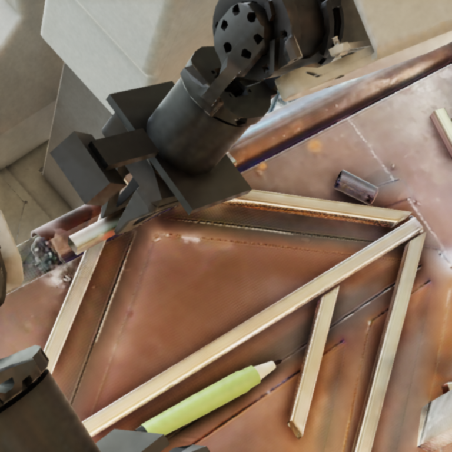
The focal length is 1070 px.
For my lab report, what is the width of the short shiny dark cylinder?
Answer:
1.6 centimeters
I'm wondering whether the short beige strip at [313, 342] is less wide than 3.1 centimeters.
[1] No
[2] Yes
Answer:
[2] Yes
Say which is physically larger, the short beige strip at [313, 342] or the short shiny dark cylinder.
[1] the short shiny dark cylinder
[2] the short beige strip
Answer:
[2] the short beige strip
